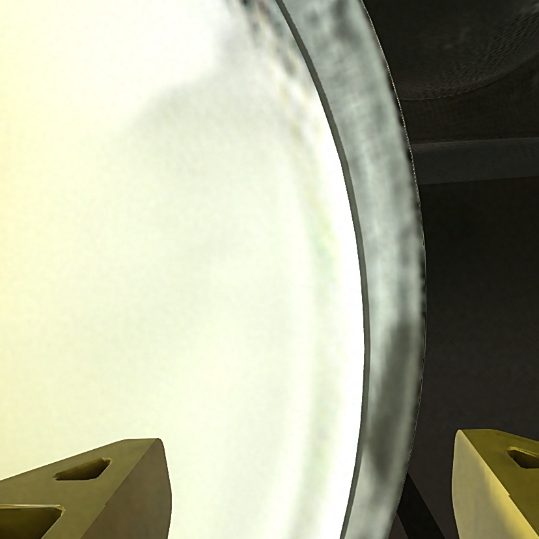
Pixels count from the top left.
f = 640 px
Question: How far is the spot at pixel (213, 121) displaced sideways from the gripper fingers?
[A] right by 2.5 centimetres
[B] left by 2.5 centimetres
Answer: [B]

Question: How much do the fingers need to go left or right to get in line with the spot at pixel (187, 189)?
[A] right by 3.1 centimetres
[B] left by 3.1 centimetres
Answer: [B]

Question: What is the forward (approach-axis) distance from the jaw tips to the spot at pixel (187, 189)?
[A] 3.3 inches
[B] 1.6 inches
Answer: [A]

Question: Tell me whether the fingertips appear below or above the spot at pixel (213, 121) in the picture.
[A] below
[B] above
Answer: [A]

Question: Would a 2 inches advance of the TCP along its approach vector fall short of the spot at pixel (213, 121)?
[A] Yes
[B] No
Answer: [A]

